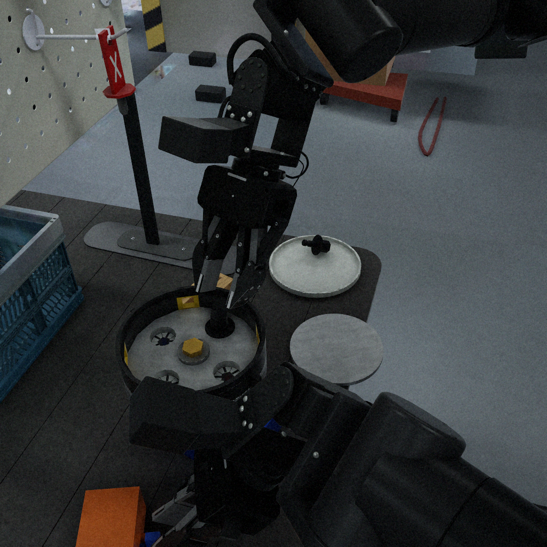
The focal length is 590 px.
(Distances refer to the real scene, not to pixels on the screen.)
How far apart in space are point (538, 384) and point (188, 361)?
4.221 feet

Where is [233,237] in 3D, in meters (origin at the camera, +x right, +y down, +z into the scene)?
(-0.042, -0.038, 0.625)

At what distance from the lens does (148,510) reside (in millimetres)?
625

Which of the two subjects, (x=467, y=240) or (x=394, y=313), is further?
(x=467, y=240)

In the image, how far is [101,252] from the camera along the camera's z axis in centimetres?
95.8

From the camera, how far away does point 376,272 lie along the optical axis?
911 millimetres

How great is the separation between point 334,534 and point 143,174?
25.23 inches

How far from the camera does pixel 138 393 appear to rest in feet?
1.433

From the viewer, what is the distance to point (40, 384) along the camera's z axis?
2.475ft

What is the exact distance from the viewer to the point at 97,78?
70.8 cm

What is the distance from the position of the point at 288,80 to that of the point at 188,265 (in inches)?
17.63

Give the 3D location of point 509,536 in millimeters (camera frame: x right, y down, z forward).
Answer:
(127, 142, 320)

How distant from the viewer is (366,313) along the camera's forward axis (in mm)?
843

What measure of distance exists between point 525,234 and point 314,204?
0.762 m

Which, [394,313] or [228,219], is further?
[394,313]

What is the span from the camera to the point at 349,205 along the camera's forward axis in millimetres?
2251

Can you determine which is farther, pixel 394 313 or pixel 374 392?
pixel 394 313

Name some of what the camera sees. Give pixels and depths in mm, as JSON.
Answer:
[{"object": "disc", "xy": [351, 356], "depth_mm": 774}, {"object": "hub cap", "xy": [304, 269], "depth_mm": 913}]
